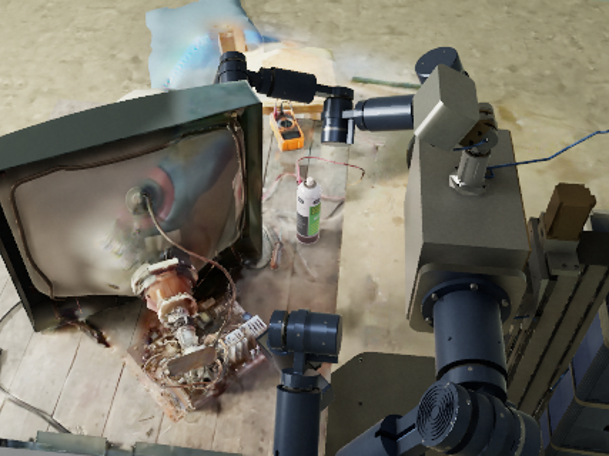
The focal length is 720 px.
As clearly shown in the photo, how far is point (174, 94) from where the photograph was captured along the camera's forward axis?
1.342m

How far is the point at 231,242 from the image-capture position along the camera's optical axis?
1561 mm

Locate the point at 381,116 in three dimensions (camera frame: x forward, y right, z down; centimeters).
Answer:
(165.8, 17.6, -25.6)

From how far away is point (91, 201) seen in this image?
1254mm

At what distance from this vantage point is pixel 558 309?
4.358 feet

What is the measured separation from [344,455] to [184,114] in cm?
65.0

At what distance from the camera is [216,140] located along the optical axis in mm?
1339

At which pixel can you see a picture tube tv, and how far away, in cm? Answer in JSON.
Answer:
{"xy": [64, 262], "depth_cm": 131.4}

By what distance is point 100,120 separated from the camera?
4.219 feet

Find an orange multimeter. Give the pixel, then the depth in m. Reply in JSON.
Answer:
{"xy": [287, 134], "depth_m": 1.962}

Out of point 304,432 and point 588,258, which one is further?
point 588,258

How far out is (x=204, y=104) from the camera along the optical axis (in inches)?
52.19

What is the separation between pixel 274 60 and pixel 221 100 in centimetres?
152.6

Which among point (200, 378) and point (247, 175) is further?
point (247, 175)

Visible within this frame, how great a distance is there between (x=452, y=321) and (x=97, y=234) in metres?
0.625

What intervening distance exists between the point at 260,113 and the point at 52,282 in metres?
0.519

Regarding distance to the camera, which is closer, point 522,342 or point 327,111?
point 522,342

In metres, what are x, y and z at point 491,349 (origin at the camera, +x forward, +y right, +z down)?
(1.046, 0.268, 0.175)

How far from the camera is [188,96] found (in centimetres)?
134.1
